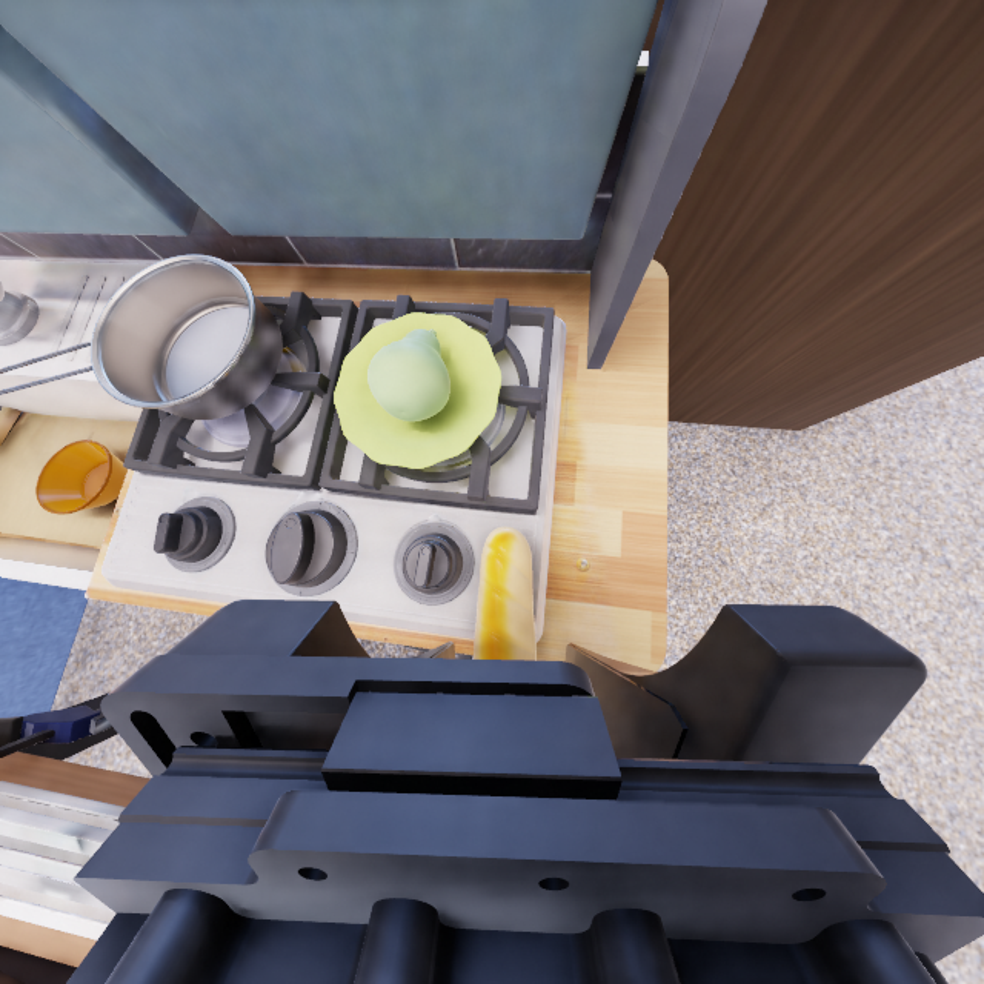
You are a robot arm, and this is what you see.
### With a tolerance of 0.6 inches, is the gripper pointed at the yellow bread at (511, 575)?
no

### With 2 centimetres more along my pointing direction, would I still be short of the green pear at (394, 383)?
yes

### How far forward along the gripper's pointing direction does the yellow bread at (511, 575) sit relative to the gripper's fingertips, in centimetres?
The yellow bread at (511, 575): 1.6 centimetres.

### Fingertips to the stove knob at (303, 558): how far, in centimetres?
roughly 12.4 centimetres

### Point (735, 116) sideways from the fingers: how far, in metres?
Looks like 0.176 metres to the right.

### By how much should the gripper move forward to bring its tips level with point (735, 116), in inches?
8.8 inches.

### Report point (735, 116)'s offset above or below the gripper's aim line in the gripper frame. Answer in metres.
You'd move 0.317 metres up.

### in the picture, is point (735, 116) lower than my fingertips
No.

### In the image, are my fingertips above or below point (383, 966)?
The fingertips appear above point (383, 966) in the image.

